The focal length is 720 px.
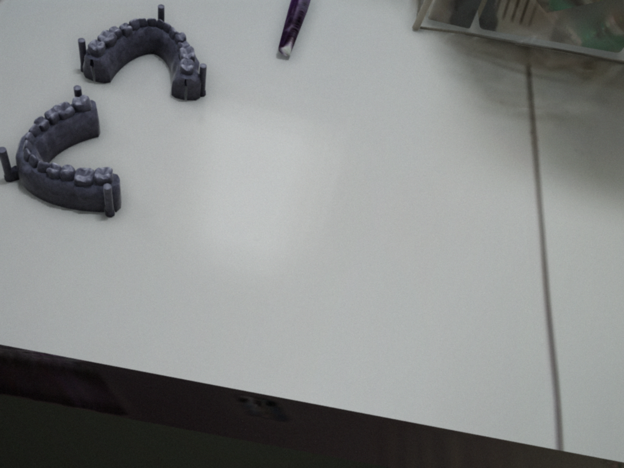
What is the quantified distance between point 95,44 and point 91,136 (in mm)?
65

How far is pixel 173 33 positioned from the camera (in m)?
0.491

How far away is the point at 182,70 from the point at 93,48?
2.31 inches

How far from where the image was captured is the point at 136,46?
0.499 metres

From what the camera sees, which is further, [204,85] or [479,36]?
[479,36]

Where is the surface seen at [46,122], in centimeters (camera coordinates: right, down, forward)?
(-15.7, -6.6, 42.8)

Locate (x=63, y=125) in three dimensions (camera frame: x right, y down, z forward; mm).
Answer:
(-151, -66, 438)

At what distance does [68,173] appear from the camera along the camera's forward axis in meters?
0.409

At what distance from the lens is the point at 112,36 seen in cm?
47.8

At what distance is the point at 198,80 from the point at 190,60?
0.014 m

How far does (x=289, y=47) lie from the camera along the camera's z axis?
52.7cm

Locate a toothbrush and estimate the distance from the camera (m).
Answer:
(292, 24), 0.538 m

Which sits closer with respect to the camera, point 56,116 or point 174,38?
point 56,116

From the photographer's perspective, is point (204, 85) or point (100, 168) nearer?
point (100, 168)

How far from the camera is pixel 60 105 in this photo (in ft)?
1.437

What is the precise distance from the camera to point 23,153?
41.9 centimetres

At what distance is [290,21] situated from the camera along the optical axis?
0.539m

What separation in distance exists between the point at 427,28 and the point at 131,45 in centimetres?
23.3
